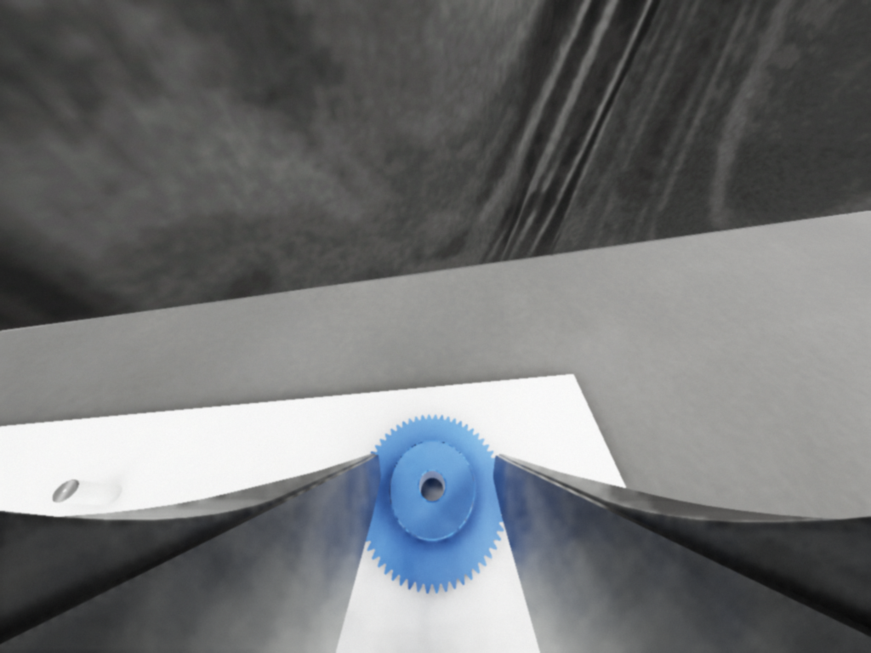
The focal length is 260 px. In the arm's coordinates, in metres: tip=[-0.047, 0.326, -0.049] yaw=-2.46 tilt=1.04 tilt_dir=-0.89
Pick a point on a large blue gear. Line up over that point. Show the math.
Large blue gear: at (446, 449)
Going straight down, the gripper lands at: (436, 469)
Gap right in the image ≈ 0.005 m
Gap up in the image ≈ 0.008 m
Image right, in the arm's axes = (cos(yaw), sin(yaw)) = (cos(-2.46), sin(-2.46)) = (-0.777, -0.630)
Image up, in the arm's axes = (-sin(yaw), cos(yaw)) = (0.630, -0.777)
Move = gap right * image right + gap up * image up = 0.005 * (-0.777, -0.630) + 0.008 * (0.630, -0.777) = (0.001, -0.009) m
New position = tip + move = (-0.047, 0.326) + (0.001, -0.009) = (-0.046, 0.317) m
Distance to move = sqrt(0.001^2 + (-0.009)^2) = 0.009 m
Lined up before the move (within 0.02 m)? 0.009 < 0.02, so yes
